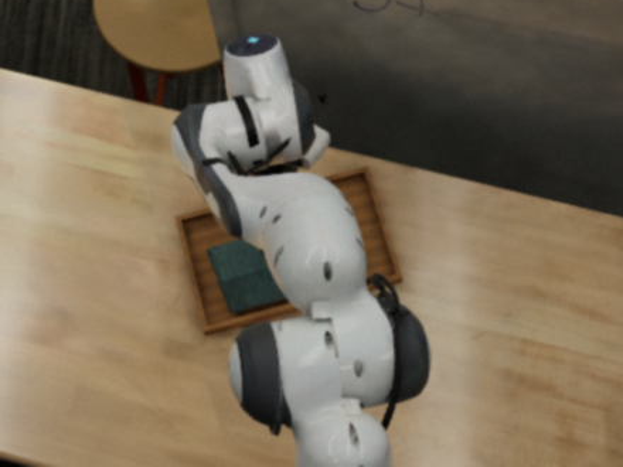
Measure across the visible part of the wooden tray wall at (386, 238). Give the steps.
Physical size ≈ 18.6 cm
Edge pixels: (366, 171), (400, 282)
Size in pixels = √((400 - 366)² + (282 - 171)²) = 116 px
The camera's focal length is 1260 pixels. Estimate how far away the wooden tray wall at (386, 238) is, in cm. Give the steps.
Distance = focal length × physical size / size in pixels = 1260 × 18.6 / 116 = 202.0 cm
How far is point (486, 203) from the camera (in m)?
1.979
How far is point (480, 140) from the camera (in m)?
2.204
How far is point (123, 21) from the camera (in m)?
2.455
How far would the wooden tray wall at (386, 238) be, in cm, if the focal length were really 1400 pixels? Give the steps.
Distance = focal length × physical size / size in pixels = 1400 × 18.6 / 116 = 224.5 cm
